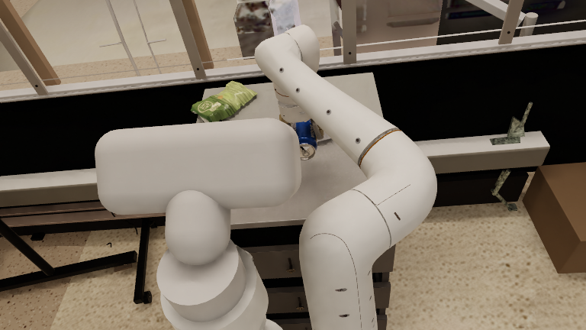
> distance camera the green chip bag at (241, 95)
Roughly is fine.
1.3 meters
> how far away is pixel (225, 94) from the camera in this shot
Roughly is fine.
1.3 meters
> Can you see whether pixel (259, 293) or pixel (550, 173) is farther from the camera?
pixel (550, 173)
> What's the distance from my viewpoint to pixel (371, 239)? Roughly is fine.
0.5 meters
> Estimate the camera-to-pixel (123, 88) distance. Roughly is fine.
1.5 meters
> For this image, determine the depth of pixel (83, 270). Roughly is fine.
1.9 meters
